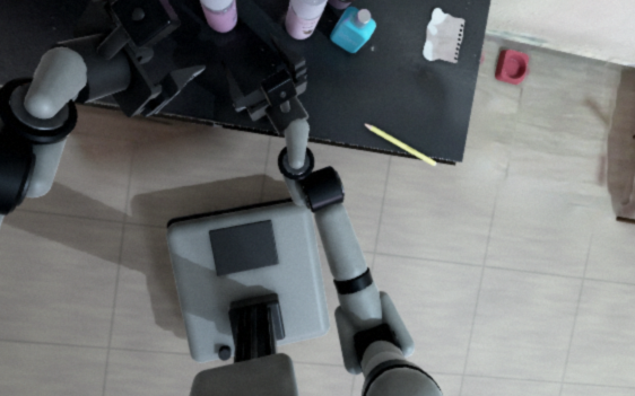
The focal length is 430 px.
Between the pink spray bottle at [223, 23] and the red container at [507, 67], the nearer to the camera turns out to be the pink spray bottle.
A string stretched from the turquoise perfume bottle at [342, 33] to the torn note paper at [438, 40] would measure 0.21 m.
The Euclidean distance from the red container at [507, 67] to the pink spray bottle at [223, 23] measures 1.35 m.
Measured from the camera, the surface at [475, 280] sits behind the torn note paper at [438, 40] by 0.95 m.
